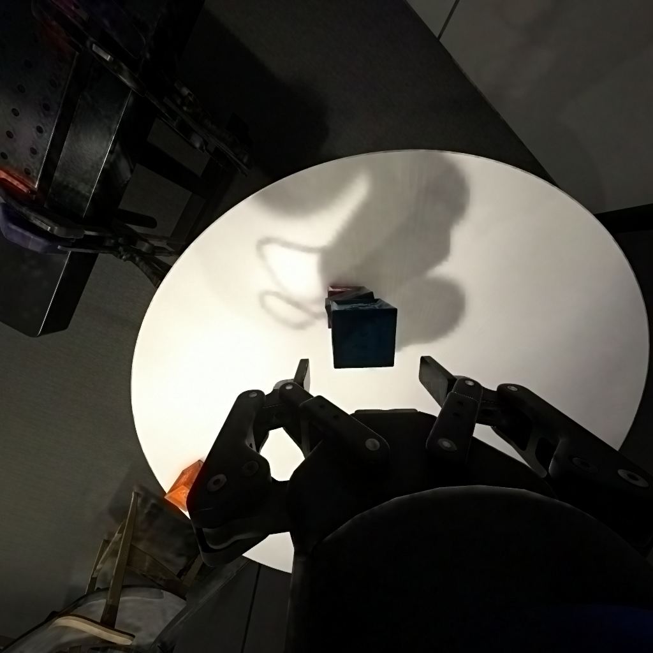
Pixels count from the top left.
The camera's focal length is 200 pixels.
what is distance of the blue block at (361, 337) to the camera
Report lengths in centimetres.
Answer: 17.6
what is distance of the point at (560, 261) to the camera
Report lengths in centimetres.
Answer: 31.1
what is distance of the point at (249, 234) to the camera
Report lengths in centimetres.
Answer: 29.7
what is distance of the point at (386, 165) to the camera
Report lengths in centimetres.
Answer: 27.3
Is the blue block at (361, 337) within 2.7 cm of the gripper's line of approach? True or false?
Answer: True.
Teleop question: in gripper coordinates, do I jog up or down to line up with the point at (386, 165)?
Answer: up
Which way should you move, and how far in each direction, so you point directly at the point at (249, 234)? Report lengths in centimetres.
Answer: 14.5 left; 12.0 up
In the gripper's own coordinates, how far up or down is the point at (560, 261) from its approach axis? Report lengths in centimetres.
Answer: 8.3 up
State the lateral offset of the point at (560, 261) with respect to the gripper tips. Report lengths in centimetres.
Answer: 33.1 right
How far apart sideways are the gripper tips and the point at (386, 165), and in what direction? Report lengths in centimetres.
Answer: 5.0 right
